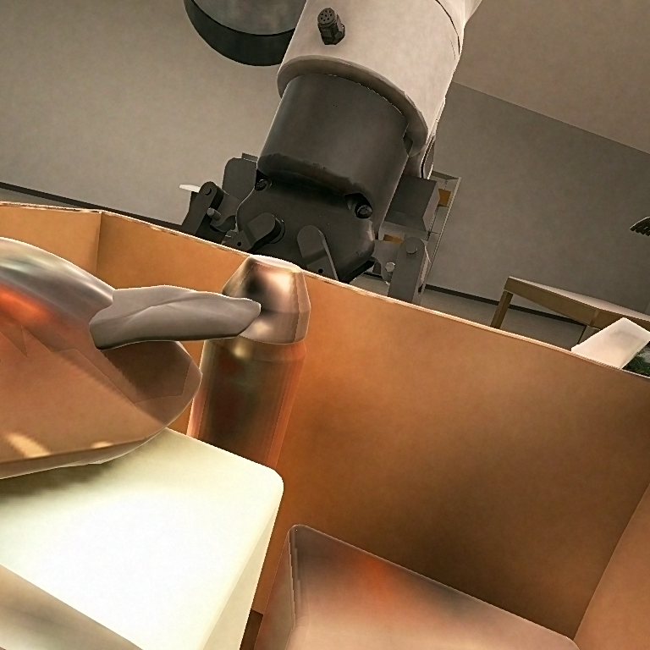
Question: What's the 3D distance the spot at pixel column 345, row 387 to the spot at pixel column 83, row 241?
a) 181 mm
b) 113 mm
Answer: b

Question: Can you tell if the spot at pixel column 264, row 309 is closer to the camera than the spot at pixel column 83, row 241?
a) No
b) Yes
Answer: b

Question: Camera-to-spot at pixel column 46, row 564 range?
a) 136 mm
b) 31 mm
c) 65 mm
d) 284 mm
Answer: c

